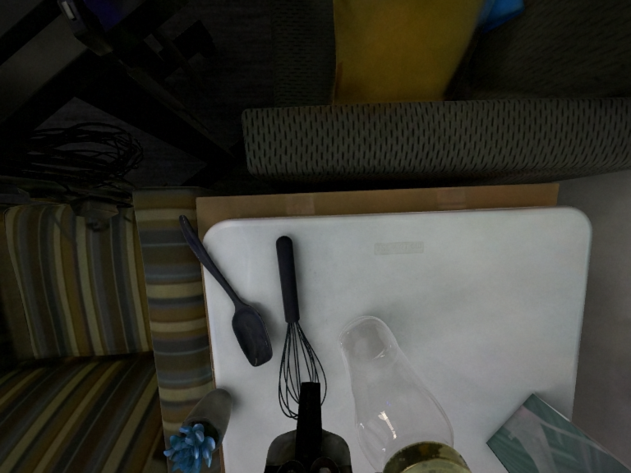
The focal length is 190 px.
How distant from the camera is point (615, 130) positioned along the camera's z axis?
31.8 cm

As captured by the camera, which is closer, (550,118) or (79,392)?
(550,118)

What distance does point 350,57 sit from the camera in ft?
1.21

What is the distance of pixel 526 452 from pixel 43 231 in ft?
3.80

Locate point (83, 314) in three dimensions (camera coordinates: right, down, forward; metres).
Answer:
(-0.668, 0.223, 0.541)

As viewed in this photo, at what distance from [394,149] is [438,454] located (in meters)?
0.36

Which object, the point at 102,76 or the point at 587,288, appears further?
the point at 587,288

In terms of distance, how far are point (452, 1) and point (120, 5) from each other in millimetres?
485

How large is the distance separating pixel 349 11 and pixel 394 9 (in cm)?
8.0

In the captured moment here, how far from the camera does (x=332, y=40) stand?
46.0cm

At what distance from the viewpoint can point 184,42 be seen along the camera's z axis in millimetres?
774

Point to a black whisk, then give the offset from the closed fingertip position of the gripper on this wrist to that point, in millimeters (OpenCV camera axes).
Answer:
(290, 294), offset (-32, -16, 147)

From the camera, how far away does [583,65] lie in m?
0.29

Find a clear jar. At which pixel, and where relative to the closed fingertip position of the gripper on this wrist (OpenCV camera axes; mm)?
(389, 387), offset (71, 42, 58)

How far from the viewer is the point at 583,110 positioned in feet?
1.03

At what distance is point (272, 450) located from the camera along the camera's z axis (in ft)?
0.27

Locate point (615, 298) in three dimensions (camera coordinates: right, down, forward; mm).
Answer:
(642, 133, 402)

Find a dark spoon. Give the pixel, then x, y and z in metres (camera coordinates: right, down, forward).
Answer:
(254,327), at (-0.094, 0.140, 0.289)

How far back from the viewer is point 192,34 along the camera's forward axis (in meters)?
0.77

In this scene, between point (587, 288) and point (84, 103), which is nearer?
point (587, 288)

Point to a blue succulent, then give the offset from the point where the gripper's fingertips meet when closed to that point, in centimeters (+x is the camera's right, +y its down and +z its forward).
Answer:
(186,449), offset (-16.1, 17.5, 12.5)
